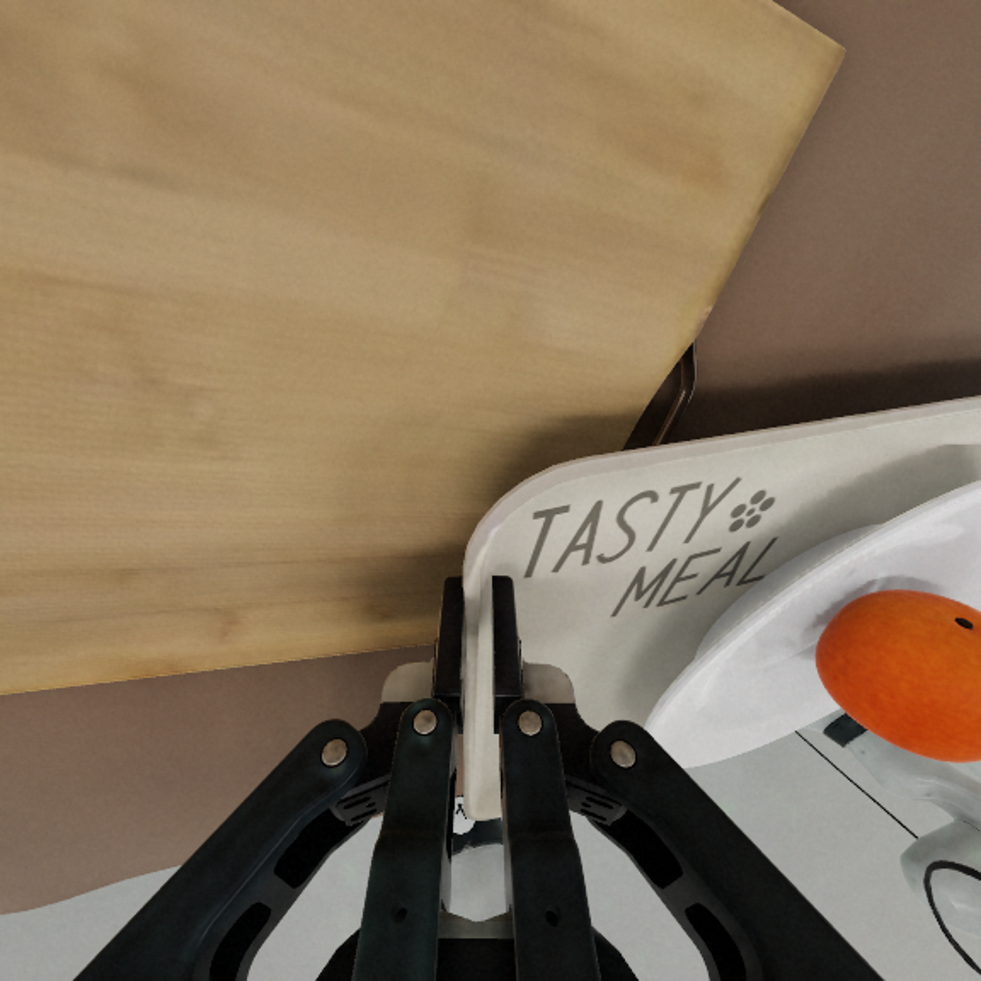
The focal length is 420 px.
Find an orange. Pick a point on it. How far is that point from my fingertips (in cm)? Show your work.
Where the fingertips would meet: pixel (478, 598), depth ≈ 13.5 cm
Orange: pixel (876, 648), depth ≈ 19.6 cm
Ahead = object depth - fingertip depth = 19.6 - 13.5 = 6.1 cm
Right of the fingertips ≈ 18.3 cm
Down from the fingertips ≈ 3.9 cm
Straight-line distance = √(ahead² + right² + down²) = √(6.1² + 18.3² + 3.9²) = 19.7 cm
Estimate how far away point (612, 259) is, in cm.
12.1
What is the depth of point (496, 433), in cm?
14.7
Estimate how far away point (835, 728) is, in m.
0.80
